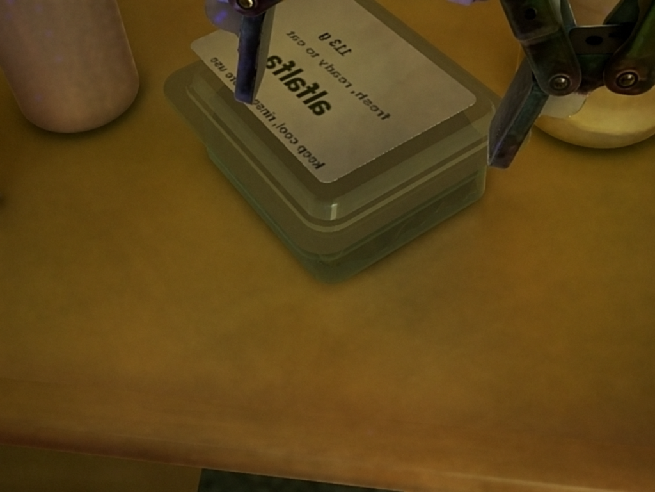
Need depth of the food container located at <331, 269> from the camera.
A) 34.8 centimetres
B) 52.7 centimetres
Answer:
A
Need depth of the spot at pixel <499, 425> from the camera.
A) 14.2 centimetres
B) 46.5 centimetres
C) 21.1 centimetres
D) 31.3 centimetres
Answer:
D
Need depth of the spot at pixel <649, 446> from the camera.
A) 8.0 centimetres
B) 30.6 centimetres
C) 15.7 centimetres
D) 59.7 centimetres
Answer:
B
Need depth of the spot at pixel <503, 7> from the camera.
A) 37.3 centimetres
B) 11.4 centimetres
C) 20.6 centimetres
D) 67.5 centimetres
Answer:
C
